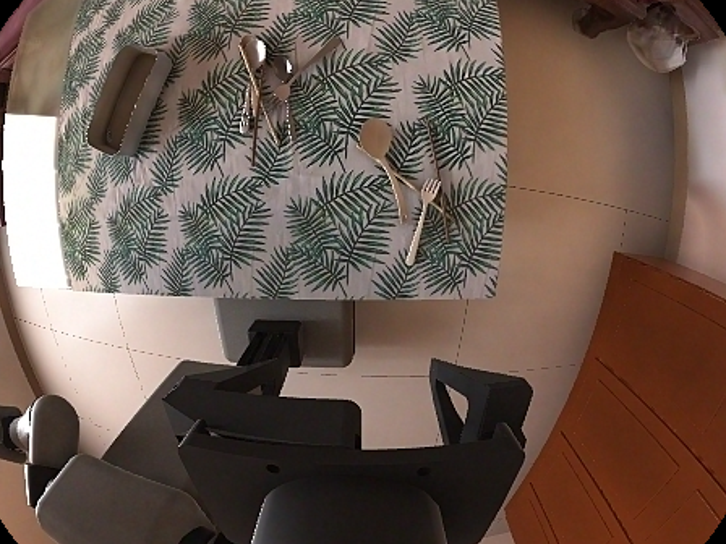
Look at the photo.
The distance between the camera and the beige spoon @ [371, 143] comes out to 452 millimetres.
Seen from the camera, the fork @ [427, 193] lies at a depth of 473 millimetres.
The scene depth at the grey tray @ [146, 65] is 392 millimetres.
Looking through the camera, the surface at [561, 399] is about 1288 millimetres away.
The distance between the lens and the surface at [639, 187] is 962 millimetres.
